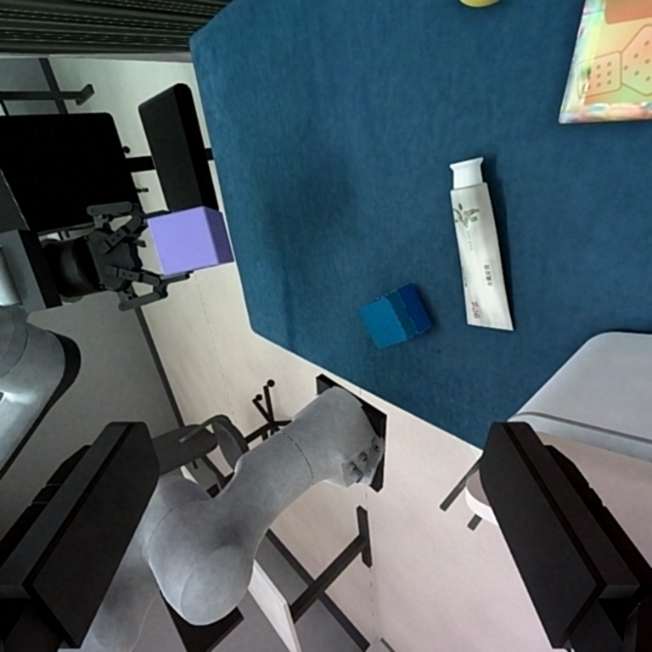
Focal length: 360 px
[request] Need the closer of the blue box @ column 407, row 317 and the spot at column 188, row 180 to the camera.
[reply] blue box @ column 407, row 317
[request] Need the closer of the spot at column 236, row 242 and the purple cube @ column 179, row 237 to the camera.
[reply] purple cube @ column 179, row 237
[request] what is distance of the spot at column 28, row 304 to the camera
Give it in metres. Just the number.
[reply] 0.409
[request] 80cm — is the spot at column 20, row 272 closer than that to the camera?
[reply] yes
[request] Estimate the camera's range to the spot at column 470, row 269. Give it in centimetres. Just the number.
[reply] 39.0
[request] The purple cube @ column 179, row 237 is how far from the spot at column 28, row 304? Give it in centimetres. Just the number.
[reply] 18.4
